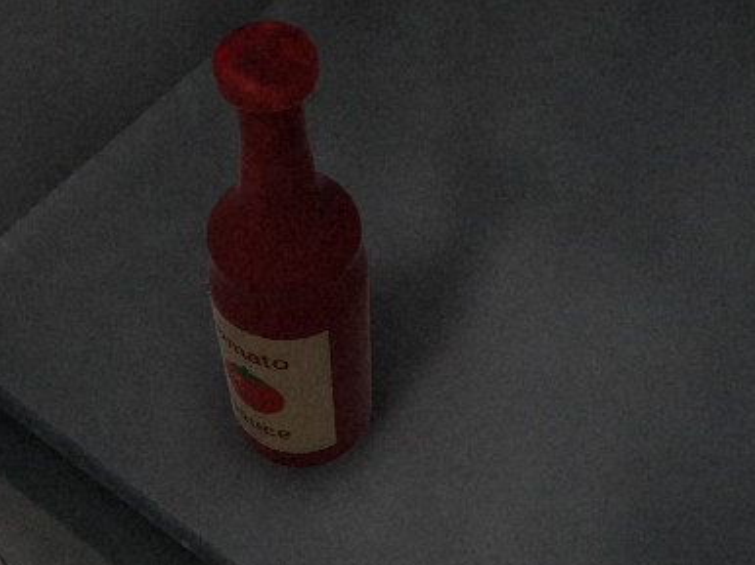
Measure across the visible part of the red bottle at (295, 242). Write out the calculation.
Actual size ≈ 2.8 cm
Edges: (207, 246), (361, 240)
Size in the image = √((361 - 207)² + (246 - 240)²) = 154 px
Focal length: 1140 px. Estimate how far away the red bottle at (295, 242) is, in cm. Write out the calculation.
Distance = focal length × actual size / size in the image = 1140 × 2.8 / 154 = 20.7 cm
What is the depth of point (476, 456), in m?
0.253
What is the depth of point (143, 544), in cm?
25.0
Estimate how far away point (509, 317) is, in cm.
27.6
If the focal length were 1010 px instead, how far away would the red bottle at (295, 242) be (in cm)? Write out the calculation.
Distance = focal length × actual size / size in the image = 1010 × 2.8 / 154 = 18.4 cm
